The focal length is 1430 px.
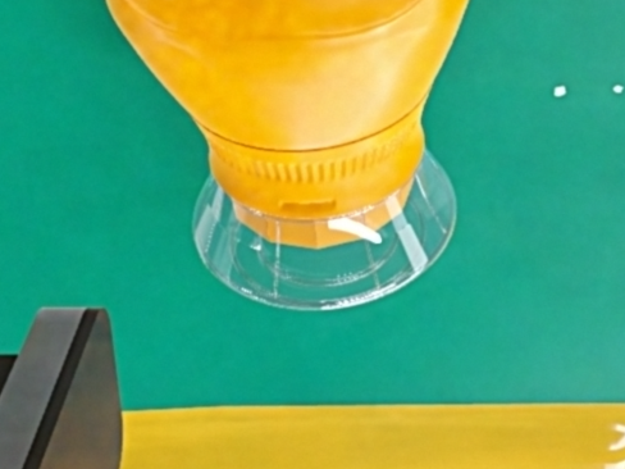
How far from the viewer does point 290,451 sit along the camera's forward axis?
1.515ft

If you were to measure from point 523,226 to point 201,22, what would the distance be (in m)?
0.149

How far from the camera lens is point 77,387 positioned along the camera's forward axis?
14.9cm

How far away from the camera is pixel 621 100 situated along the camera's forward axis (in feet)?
1.176

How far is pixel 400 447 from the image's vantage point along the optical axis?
1.497 feet

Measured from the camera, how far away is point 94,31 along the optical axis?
0.357 metres

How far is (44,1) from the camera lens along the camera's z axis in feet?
1.157

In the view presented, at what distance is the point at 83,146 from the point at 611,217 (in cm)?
14.3

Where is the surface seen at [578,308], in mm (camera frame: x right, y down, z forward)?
(77, 21, 411)

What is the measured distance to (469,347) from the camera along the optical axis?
426mm

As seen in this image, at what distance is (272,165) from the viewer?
1.004 ft

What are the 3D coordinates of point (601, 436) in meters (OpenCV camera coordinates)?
(0.091, 0.063, 0.446)

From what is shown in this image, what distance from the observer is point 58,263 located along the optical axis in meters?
0.414

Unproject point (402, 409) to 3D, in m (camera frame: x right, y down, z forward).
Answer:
(0.028, 0.054, 0.447)
